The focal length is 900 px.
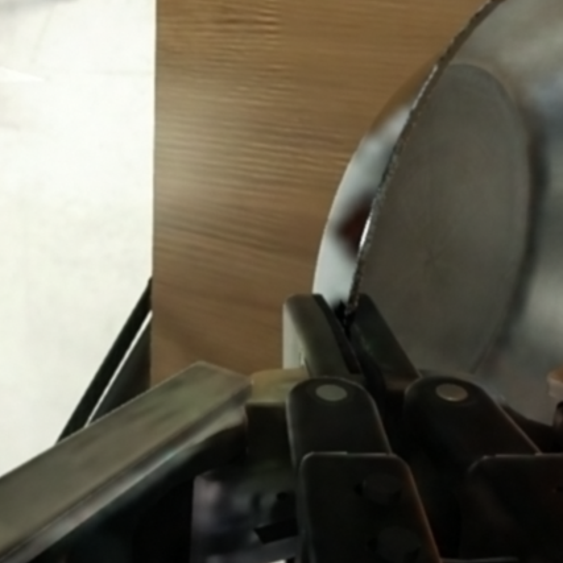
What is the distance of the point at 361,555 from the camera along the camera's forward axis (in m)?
0.089

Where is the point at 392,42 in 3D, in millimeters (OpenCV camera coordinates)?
(50, -110, 414)

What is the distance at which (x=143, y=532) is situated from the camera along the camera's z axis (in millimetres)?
109

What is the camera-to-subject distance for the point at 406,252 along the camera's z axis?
0.212 m

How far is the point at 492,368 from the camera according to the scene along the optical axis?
25.6cm

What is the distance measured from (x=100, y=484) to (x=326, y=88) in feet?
1.177

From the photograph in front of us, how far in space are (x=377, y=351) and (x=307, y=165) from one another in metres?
0.313

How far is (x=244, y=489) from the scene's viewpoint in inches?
4.71

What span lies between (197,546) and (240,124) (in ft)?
1.181

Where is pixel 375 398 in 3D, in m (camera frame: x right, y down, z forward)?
(0.014, 0.018, 0.143)

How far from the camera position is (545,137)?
0.797 ft

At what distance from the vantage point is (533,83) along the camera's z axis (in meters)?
0.229

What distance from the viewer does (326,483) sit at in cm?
9.9

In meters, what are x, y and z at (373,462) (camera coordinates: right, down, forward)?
(0.010, 0.020, 0.104)

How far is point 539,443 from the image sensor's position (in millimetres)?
130
